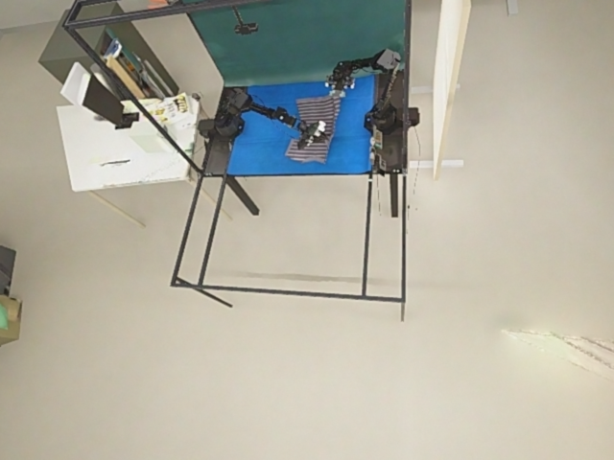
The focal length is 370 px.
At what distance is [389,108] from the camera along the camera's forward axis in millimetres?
1951

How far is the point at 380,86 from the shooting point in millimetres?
2166

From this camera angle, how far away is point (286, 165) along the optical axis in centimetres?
209.2

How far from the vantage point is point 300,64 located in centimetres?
224.4

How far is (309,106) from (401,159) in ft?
2.21

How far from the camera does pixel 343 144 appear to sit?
6.758 feet

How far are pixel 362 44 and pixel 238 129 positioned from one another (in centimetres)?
86.5

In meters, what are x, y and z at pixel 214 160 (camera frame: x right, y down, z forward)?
(-0.564, -0.424, 2.230)

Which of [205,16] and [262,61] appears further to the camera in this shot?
[262,61]

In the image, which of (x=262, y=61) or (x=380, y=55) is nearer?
(x=380, y=55)

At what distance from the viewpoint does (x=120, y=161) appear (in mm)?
2419

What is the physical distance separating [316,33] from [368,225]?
112.7 centimetres

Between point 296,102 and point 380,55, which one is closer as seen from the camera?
point 380,55

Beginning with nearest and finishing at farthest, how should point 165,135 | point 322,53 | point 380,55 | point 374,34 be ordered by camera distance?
1. point 380,55
2. point 165,135
3. point 374,34
4. point 322,53

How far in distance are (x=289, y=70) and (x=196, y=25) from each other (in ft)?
1.91

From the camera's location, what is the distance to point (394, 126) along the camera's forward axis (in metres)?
1.99

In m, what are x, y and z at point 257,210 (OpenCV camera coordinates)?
(-0.382, -0.152, 2.830)

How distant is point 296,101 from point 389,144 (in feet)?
2.19

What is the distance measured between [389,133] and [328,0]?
736 millimetres

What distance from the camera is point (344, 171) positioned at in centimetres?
198.8

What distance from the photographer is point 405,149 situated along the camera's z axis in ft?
5.64

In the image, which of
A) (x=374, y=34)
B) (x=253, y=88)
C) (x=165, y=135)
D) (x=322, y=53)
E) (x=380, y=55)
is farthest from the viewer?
(x=253, y=88)

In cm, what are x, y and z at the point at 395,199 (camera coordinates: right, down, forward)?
(56.9, -19.4, 234.7)
